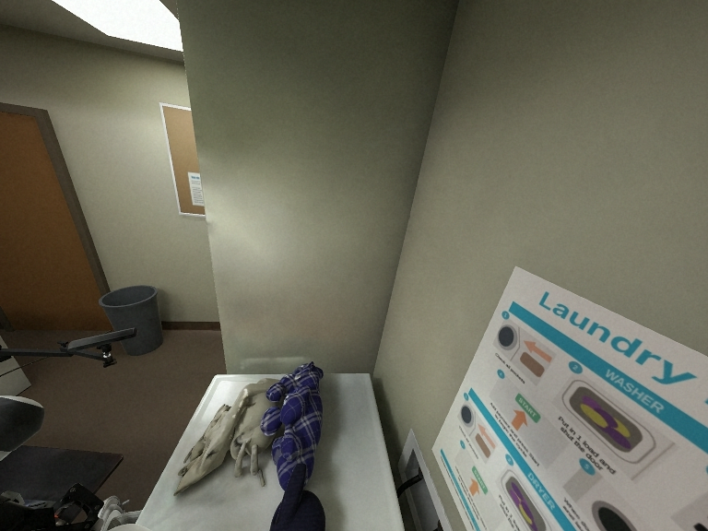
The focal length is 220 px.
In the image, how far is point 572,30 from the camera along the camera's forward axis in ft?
1.127

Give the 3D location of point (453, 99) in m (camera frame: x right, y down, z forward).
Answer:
(0.289, -0.485, 0.632)

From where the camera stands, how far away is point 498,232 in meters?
0.460

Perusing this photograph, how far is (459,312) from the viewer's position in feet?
1.848

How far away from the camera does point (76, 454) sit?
906 millimetres

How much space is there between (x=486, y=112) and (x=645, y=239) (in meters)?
0.414

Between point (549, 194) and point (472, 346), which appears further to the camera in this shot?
point (472, 346)

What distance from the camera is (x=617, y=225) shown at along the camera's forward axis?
284mm

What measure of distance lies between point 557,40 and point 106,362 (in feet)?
5.314

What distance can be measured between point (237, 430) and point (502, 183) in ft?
3.193

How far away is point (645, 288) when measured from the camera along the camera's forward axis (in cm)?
25.7

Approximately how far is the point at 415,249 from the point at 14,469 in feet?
5.803

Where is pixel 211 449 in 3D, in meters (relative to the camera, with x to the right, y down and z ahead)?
(-0.397, 0.513, 0.604)

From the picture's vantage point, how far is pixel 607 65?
0.301 meters

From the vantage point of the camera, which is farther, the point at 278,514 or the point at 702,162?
the point at 278,514

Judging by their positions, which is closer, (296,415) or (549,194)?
(549,194)

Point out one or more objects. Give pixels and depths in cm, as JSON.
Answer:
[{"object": "navy cloth", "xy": [309, 507], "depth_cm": 51.7}, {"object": "beige cloth", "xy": [246, 438], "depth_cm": 64.7}, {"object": "blue plaid cloth", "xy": [287, 453], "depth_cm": 58.2}]

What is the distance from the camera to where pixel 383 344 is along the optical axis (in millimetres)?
1073
